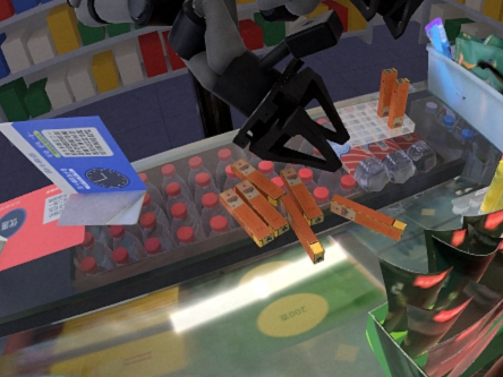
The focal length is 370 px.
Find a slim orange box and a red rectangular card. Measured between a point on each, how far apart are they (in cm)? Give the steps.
Slim orange box: at (348, 208), depth ≈ 37.6 cm
Red rectangular card: at (27, 242), depth ≈ 37.8 cm
Difference in the image plane ≈ 37.8 cm
Depth difference = 37.8 − 37.6 = 0.2 cm
Total distance = √(difference in the image plane² + depth difference²) = √(37.8² + 0.2²) = 37.8 cm
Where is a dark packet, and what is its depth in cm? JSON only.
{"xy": [424, 332], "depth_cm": 22.3}
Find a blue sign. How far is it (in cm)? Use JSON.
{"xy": [94, 156], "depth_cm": 34.8}
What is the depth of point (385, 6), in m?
0.454
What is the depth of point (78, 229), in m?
0.391
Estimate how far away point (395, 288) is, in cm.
23.8
